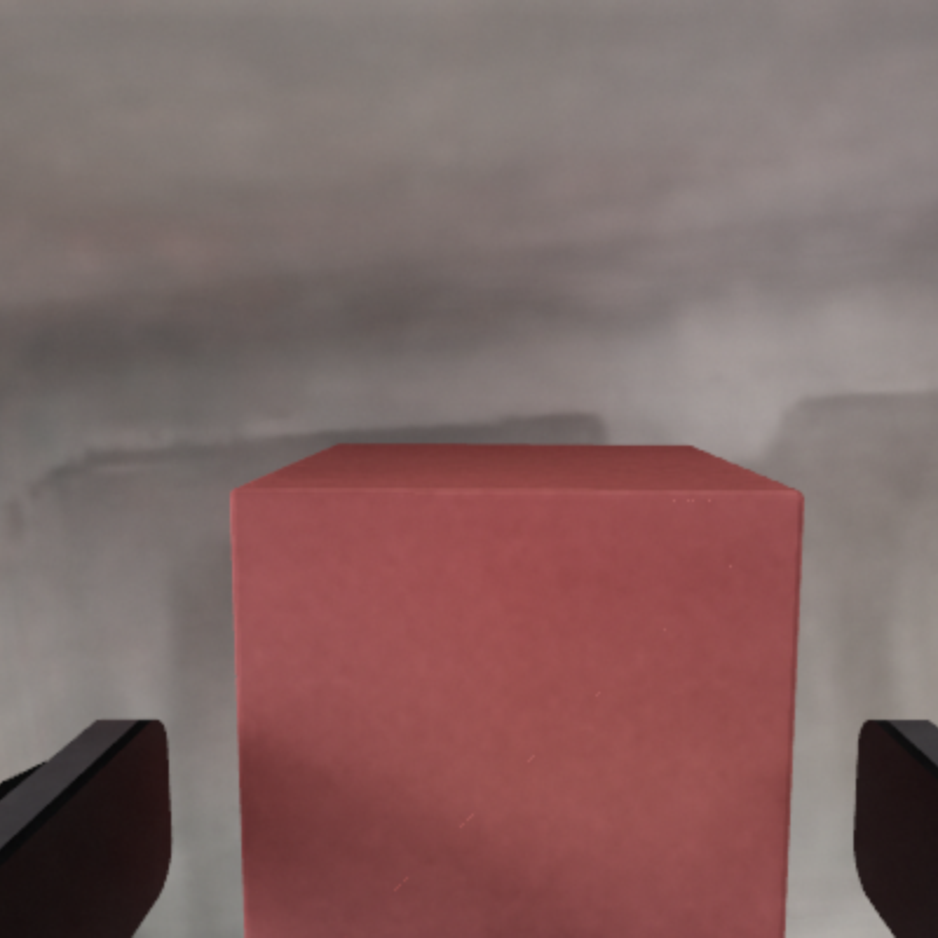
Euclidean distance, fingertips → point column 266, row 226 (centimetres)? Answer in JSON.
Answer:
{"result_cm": 8.5}
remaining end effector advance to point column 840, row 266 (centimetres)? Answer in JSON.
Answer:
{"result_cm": 6.3}
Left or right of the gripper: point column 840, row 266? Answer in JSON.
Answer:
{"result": "right"}
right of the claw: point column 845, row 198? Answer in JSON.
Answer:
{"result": true}
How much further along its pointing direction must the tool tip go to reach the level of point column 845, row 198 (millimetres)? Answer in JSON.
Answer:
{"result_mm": 41}
